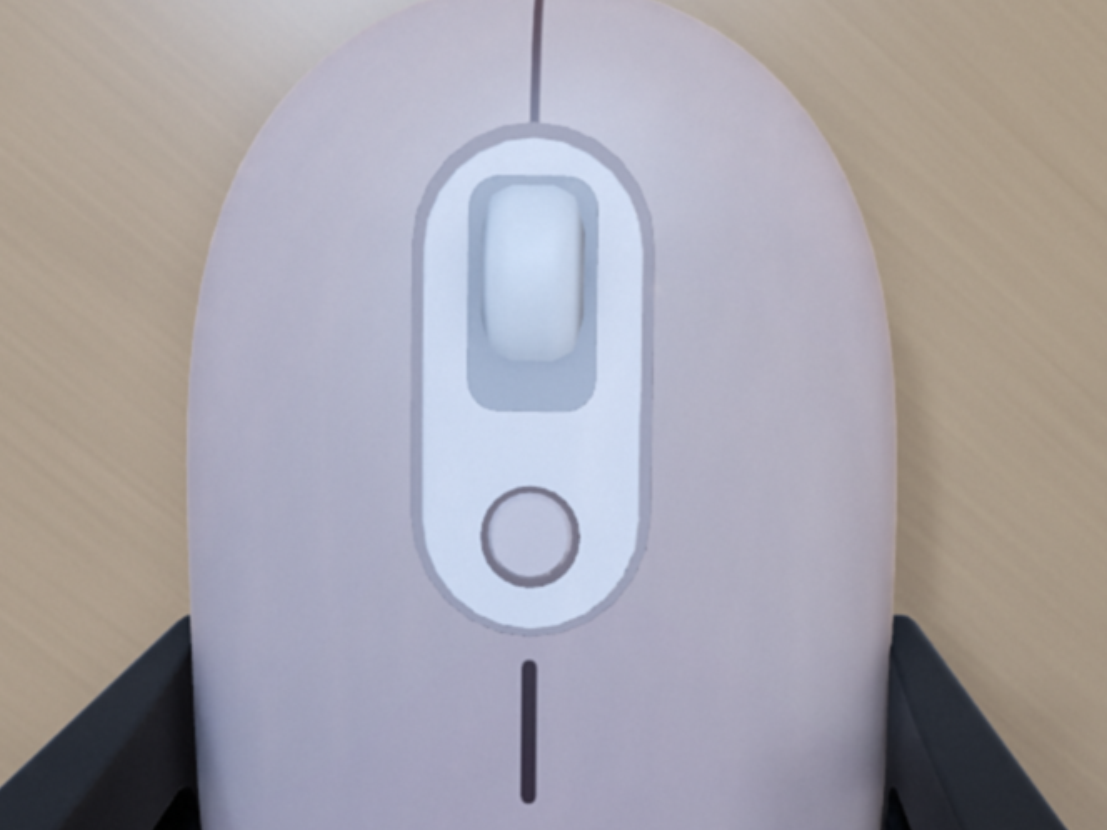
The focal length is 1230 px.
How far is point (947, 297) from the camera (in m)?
0.157
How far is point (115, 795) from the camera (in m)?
0.091
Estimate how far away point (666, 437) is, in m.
0.094
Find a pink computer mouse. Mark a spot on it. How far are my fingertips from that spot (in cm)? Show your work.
Where the fingertips would meet: at (551, 656), depth ≈ 11.5 cm
Pink computer mouse: at (587, 650), depth ≈ 9.5 cm
Ahead = object depth - fingertip depth = 9.5 - 11.5 = -2.0 cm
Right of the fingertips ≈ 0.5 cm
Down from the fingertips ≈ -0.3 cm
Straight-line distance = sqrt(ahead^2 + right^2 + down^2) = sqrt((-2.0)^2 + 0.5^2 + (-0.3)^2) = 2.1 cm
